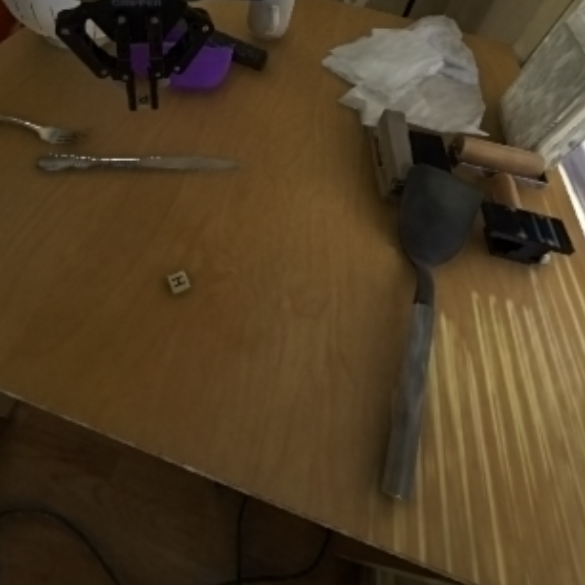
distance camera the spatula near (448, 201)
roughly 19.4 in
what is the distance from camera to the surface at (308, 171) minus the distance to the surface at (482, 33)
roughly -21.9 in
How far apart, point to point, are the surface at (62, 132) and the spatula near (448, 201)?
roughly 19.6 in
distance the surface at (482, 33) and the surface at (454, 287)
roughly 40.7 in
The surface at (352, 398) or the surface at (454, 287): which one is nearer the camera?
the surface at (352, 398)
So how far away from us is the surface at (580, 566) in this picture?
roughly 16.1 in
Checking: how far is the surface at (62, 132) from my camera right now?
roughly 16.7 in
